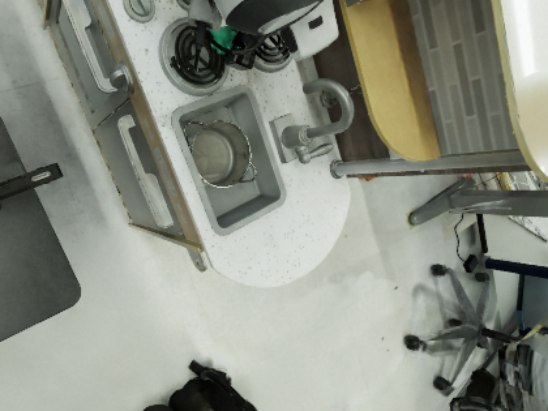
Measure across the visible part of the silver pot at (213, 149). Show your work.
Real size ≈ 13.0 cm
Edge pixels: (212, 121), (229, 187)
Apparent size = √((229 - 212)² + (187 - 121)²) = 68 px
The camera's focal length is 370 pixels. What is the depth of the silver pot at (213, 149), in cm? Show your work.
Depth = focal length × real size / apparent size = 370 × 13.0 / 68 = 70.7 cm
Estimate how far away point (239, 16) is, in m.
0.331
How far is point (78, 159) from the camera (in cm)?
112.0
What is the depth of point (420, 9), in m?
0.558
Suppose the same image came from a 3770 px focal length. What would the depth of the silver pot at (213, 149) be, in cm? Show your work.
Depth = focal length × real size / apparent size = 3770 × 13.0 / 68 = 720.7 cm
